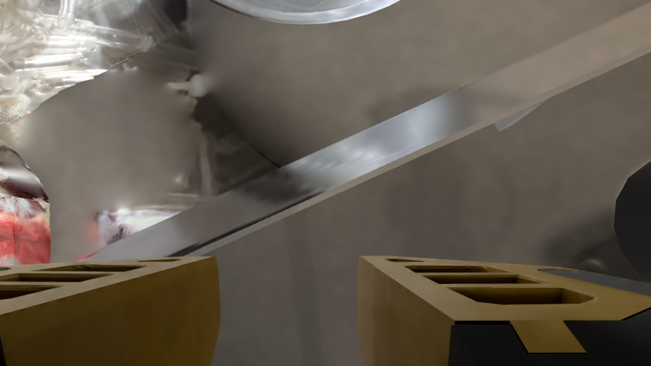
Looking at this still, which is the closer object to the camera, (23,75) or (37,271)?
(37,271)

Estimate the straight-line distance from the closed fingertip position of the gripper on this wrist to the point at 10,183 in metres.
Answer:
0.33

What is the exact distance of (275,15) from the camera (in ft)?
1.16

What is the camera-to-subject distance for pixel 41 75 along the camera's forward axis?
0.39 m

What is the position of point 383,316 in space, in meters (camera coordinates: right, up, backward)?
(0.007, -0.016, -0.066)

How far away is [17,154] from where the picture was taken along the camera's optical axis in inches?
15.05

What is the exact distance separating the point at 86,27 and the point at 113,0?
0.03 m

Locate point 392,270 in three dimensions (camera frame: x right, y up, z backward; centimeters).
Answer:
(0.8, -1.1, -6.8)

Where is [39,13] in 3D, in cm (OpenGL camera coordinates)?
(-21.0, 12.4, -39.4)

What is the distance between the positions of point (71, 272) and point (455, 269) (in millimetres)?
50

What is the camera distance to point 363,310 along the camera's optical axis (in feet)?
0.29

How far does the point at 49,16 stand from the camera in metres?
0.39

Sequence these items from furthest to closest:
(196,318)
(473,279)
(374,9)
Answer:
1. (374,9)
2. (196,318)
3. (473,279)

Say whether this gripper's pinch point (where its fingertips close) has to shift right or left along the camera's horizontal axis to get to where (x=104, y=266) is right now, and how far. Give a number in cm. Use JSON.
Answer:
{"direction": "left", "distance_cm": 2.4}

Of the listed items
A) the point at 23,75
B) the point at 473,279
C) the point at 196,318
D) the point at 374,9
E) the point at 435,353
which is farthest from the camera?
the point at 23,75

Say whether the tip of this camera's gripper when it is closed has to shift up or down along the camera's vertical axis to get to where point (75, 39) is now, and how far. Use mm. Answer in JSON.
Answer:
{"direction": "up", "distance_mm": 122}

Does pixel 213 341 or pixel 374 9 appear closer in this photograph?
pixel 213 341

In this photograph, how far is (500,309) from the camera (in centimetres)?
3.9

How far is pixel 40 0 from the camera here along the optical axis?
1.295ft

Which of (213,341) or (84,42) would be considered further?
(84,42)

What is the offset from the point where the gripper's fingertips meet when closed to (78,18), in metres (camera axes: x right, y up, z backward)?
(-0.172, 0.139, -0.294)

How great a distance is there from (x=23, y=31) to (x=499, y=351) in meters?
0.45

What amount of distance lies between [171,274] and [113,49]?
0.36 meters

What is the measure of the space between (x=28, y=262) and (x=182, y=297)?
1.054ft

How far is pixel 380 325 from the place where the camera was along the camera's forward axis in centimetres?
6.9

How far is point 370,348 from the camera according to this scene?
81 millimetres
